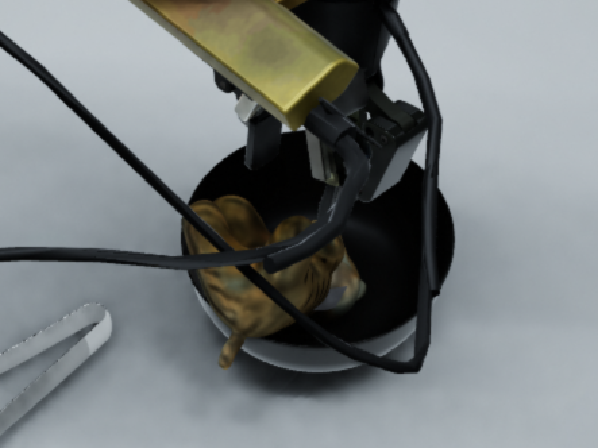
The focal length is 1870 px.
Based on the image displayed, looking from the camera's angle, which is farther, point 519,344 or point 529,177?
point 529,177

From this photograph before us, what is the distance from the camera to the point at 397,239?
122.4 cm

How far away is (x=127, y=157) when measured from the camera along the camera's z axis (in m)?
0.783

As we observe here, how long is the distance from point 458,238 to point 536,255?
0.173 feet

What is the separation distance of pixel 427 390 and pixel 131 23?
14.73 inches

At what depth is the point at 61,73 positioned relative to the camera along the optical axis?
4.372ft

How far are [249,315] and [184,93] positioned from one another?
0.273 metres

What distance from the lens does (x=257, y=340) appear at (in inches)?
44.22

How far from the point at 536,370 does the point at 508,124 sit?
0.201 metres

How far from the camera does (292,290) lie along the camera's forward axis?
3.582 feet

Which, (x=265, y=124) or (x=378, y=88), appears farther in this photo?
(x=265, y=124)

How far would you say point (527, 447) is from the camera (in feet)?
3.759

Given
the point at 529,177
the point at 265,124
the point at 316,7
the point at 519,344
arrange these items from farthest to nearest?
the point at 529,177 → the point at 519,344 → the point at 265,124 → the point at 316,7

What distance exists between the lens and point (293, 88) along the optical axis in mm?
857

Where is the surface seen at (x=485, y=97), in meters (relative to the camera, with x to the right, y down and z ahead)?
(0.131, -0.089, 1.315)

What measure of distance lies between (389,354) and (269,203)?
0.437ft

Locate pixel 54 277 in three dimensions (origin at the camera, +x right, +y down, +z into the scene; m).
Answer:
(-0.161, 0.035, 1.226)

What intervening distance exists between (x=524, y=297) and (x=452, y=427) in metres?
0.109

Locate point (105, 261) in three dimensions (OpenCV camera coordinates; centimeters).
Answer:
(-8.0, 1.5, 77.6)

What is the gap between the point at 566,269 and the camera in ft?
4.021

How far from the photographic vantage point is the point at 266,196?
1235 millimetres

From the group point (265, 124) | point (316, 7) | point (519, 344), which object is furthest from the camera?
point (519, 344)
